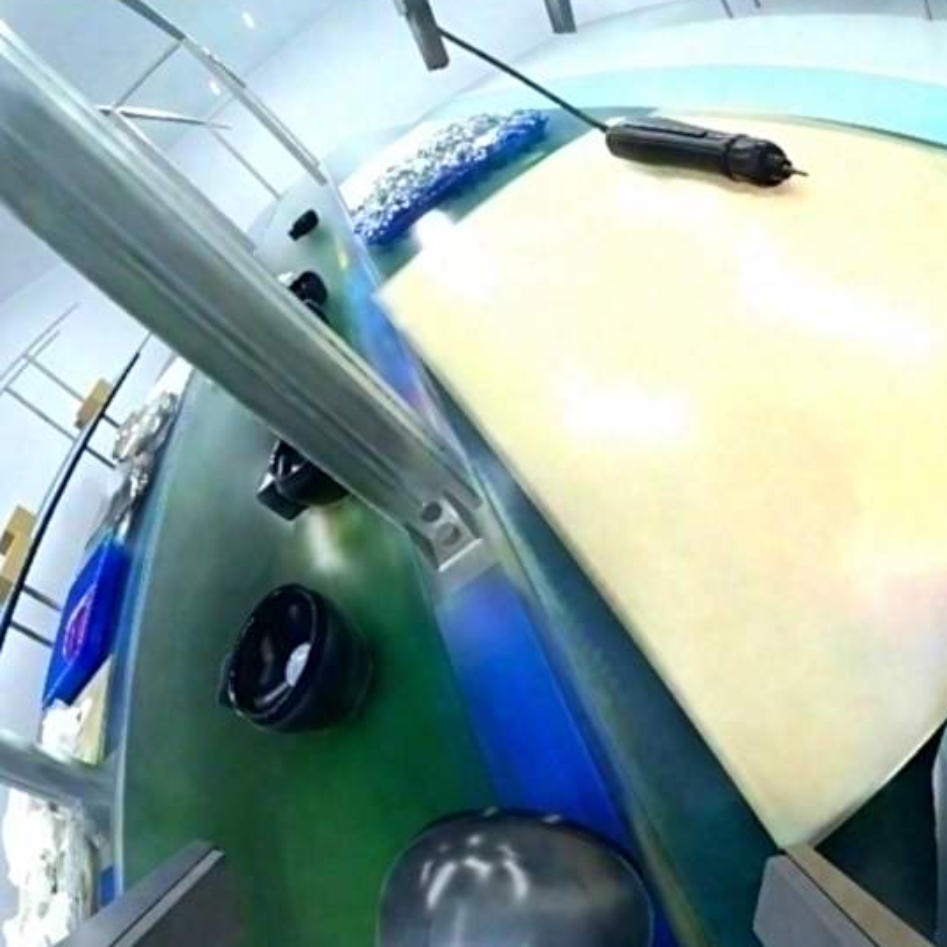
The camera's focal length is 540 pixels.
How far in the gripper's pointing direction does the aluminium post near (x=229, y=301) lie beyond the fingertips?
10.1 centimeters ahead.

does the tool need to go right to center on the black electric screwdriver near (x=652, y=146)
yep

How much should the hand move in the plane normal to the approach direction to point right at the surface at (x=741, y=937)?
Aligning the claw with the surface at (x=741, y=937) in the gripper frame takes 7.4 centimeters to the right and 6.6 centimeters down.

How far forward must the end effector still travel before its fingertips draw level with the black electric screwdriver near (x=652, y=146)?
The black electric screwdriver near (x=652, y=146) is 23.3 centimeters ahead.

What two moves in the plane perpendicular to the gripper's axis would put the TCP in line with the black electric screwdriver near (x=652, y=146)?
The in-plane displacement from the gripper axis to the black electric screwdriver near (x=652, y=146) amounts to 10.6 centimeters to the right and 34.5 centimeters up.

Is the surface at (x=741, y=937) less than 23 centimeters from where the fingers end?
yep

